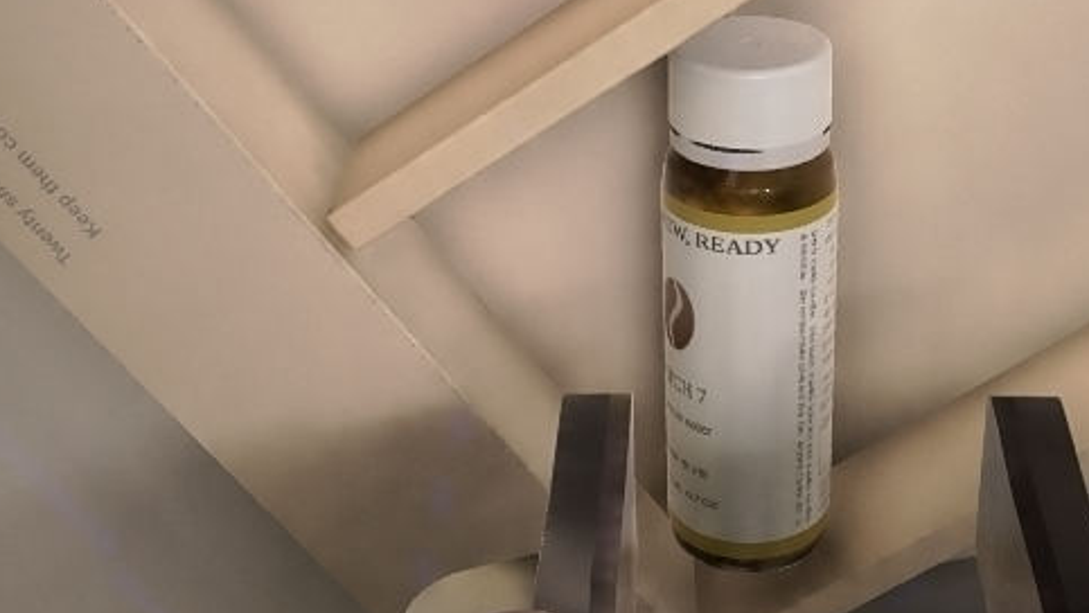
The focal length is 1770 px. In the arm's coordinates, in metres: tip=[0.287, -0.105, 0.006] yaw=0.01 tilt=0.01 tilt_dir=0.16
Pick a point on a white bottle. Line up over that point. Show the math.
White bottle: pixel (751, 413)
Spot straight below the gripper: (790, 255)
Gap right in the image: about -0.004 m
Gap up in the image: about -0.024 m
Image right, in the arm's axes = (cos(yaw), sin(yaw)) = (cos(0.01), sin(0.01)) = (1.000, 0.010)
Image up, in the arm's axes = (-sin(yaw), cos(yaw)) = (-0.010, 1.000)
Move = gap right * image right + gap up * image up = -0.004 * (1.000, 0.010) + (-0.024) * (-0.010, 1.000) = (-0.004, -0.024) m
Goal = tip + move = (0.287, -0.105) + (-0.004, -0.024) = (0.283, -0.129) m
Length of the move = sqrt((-0.004)^2 + (-0.024)^2) = 0.024 m
Lined up before moving (within 0.02 m)? 0.024 >= 0.02, so no
